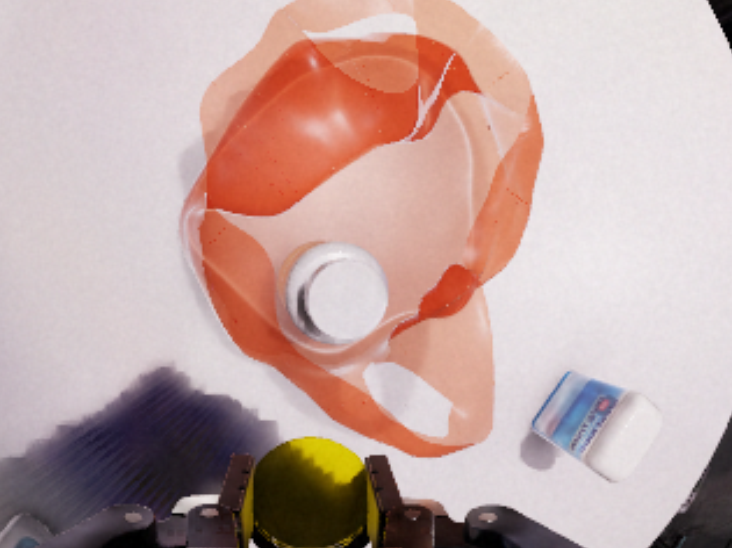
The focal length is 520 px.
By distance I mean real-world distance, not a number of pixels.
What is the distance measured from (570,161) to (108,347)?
1.216 feet

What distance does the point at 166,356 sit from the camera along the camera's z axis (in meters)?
0.33

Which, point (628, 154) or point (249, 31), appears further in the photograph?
point (628, 154)

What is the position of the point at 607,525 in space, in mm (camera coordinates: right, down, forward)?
(233, 252, 431)

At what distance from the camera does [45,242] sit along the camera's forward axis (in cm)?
30.2

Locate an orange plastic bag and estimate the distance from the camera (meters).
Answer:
(363, 110), 0.250 meters

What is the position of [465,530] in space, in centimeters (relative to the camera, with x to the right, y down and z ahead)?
(2.5, 6.4, 11.7)

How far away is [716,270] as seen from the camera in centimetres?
44.1

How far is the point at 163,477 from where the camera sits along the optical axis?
33.3cm

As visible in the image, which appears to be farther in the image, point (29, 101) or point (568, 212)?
point (568, 212)

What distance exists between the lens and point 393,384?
0.37m

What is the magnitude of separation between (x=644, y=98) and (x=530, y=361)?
25.3 centimetres

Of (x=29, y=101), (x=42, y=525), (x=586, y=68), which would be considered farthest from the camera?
(x=586, y=68)

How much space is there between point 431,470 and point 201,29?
36.4 cm

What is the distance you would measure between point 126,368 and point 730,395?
1.881 ft

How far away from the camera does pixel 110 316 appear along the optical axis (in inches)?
12.48

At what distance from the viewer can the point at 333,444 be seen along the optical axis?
16.5cm

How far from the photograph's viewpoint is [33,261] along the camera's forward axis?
0.30m
